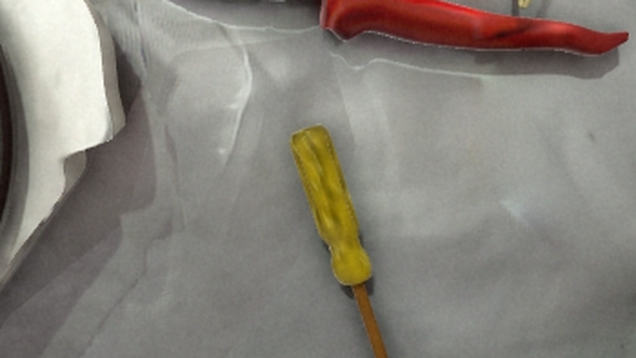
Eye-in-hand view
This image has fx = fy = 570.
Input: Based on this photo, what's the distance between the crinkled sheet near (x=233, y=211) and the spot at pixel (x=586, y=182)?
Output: 16.4 cm
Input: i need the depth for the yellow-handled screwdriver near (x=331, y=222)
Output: 25.7 cm
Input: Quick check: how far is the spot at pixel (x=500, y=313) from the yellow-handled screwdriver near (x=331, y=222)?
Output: 10.2 cm
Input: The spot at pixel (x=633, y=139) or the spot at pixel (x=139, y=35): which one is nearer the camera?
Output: The spot at pixel (x=139, y=35)
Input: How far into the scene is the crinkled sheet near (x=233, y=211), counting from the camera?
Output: 25.3 cm
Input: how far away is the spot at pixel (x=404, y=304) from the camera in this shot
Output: 29.0 cm
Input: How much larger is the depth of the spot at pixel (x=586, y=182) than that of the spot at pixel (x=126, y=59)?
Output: 5.9 cm
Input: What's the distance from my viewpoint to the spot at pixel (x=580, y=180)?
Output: 30.0 cm
